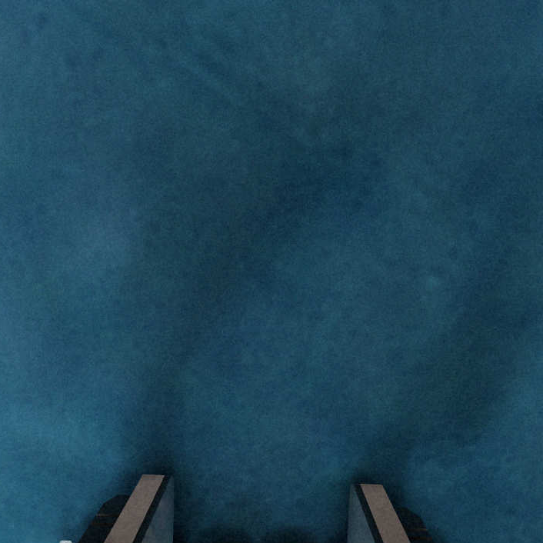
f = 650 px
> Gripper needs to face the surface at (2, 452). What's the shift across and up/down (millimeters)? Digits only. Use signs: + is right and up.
(-61, 15)
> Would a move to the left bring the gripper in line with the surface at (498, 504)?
No
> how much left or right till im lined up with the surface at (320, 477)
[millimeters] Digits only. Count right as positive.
14
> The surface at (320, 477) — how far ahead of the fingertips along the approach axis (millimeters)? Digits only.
6
